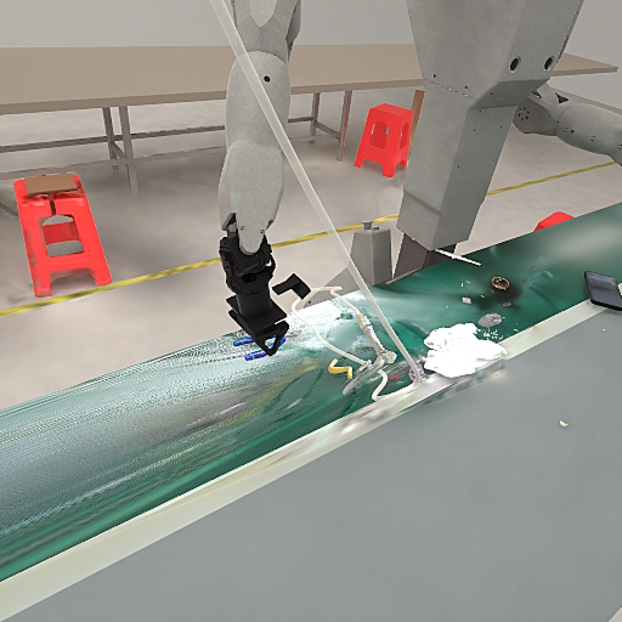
Q: Compute the norm of the vector from the spot at [102, 256] to the jointed light grey tube near [362, 322]. Report lengths in m. Return JSON.
A: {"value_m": 1.64}
Q: Which would the camera see as farther away: the black smartphone near [601, 289] or the red plastic stool near [45, 192]? Return JSON.
A: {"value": "red plastic stool"}
Q: Is the separation between the white cloth near [452, 354] and the camera under 0.6 m? Return JSON.
A: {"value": false}
Q: How far does the jointed light grey tube near [362, 322] lie from the point of view of this shot in m? Return JSON.
A: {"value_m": 1.05}
Q: Check whether the spot at [102, 256] lies at a greater depth than the spot at [407, 226]. Return JSON.
A: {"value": true}
Q: Judging by depth only, is the spot at [617, 293] nearer to the viewer than the spot at [39, 263]? Return JSON.
A: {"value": true}
Q: Measure how far the spot at [260, 305] and the white cloth near [452, 354] are from each other. Report lengths in m. Return JSON.
A: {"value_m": 0.45}
Q: i need the depth for the spot at [260, 305]
Report lengths in m. Return JSON.
A: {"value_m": 0.80}
